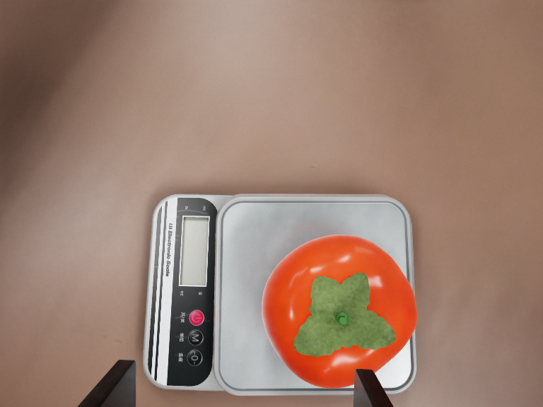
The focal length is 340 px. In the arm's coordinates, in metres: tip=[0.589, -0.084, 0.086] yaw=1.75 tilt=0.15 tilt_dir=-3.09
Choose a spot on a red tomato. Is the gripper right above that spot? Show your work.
Red tomato: pixel (352, 319)
Spot straight below the gripper: (252, 325)
Offset right in the picture ≈ 0.054 m
Offset up in the picture ≈ 0.019 m
Picture right, in the arm's axes = (cos(yaw), sin(yaw)) = (cos(1.75), sin(1.75)) = (-0.178, 0.984)
Picture up, in the arm's axes = (-sin(yaw), cos(yaw)) = (-0.984, -0.178)
Move = offset right × picture right + offset up × picture up = 0.054 × (-0.178, 0.984) + 0.019 × (-0.984, -0.178) = (-0.028, 0.050) m
New position = tip + move = (0.589, -0.084) + (-0.028, 0.050) = (0.561, -0.034) m
Length of the move = √((-0.028)² + 0.050²) = 0.057 m
Lined up (within 0.02 m)? 0.057 ≥ 0.02, so no
